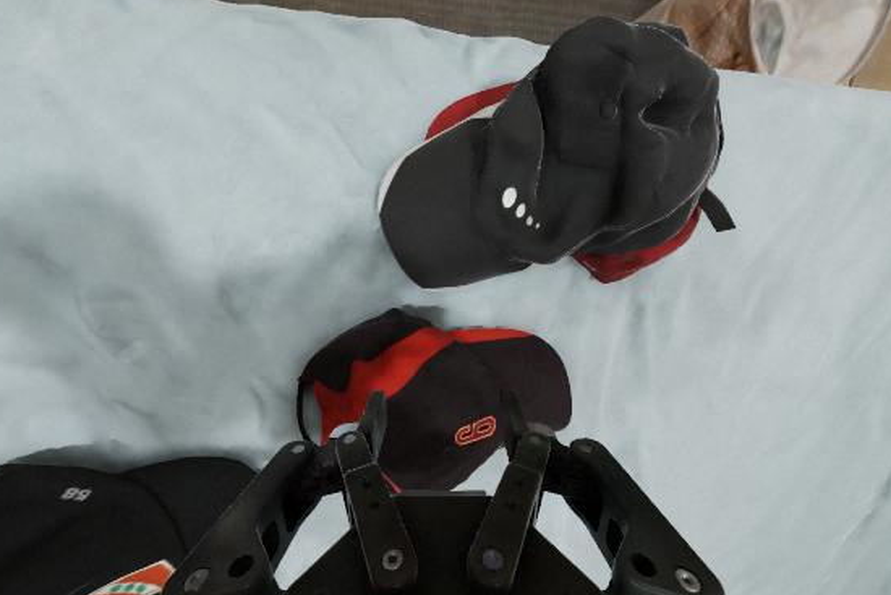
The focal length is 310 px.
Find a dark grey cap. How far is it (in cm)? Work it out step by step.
Location: (593, 174)
Opposite edges: (382, 182), (720, 112)
Size in the image = √((720 − 382)² + (182 − 112)²) = 345 px
Physical size ≈ 23.0 cm
Depth = focal length × physical size ÷ size in the image = 310 × 23.0 ÷ 345 = 20.7 cm
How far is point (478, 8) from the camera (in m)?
0.91
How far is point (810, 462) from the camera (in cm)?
50.3
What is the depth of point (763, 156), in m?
0.32
